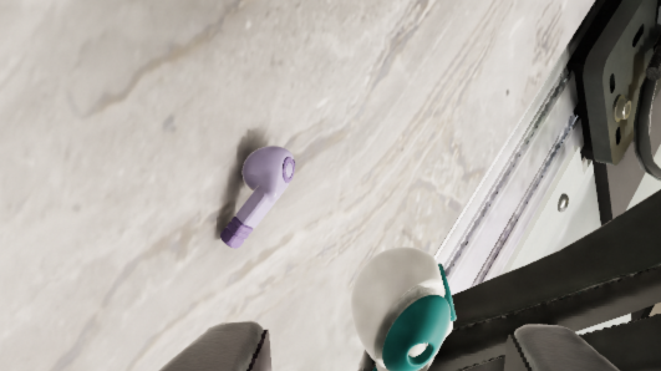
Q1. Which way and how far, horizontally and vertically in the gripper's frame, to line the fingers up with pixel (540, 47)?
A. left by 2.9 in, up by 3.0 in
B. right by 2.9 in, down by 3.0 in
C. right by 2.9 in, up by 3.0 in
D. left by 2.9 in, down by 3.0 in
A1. B. right by 2.9 in, down by 3.0 in

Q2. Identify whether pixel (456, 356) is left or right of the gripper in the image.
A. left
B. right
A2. B. right

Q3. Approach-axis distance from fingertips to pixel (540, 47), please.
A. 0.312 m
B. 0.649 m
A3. A. 0.312 m

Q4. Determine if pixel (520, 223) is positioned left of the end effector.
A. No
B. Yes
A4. A. No

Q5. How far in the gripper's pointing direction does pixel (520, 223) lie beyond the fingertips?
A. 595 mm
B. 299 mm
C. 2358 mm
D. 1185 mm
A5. B. 299 mm

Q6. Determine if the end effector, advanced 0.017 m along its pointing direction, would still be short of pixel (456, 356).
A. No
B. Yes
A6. B. Yes

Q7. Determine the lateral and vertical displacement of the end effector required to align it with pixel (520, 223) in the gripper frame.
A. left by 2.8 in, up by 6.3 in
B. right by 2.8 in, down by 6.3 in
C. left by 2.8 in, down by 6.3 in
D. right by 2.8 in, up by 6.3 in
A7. B. right by 2.8 in, down by 6.3 in

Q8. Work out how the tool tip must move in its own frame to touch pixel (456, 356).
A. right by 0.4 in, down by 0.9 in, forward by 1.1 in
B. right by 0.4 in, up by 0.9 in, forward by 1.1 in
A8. A. right by 0.4 in, down by 0.9 in, forward by 1.1 in

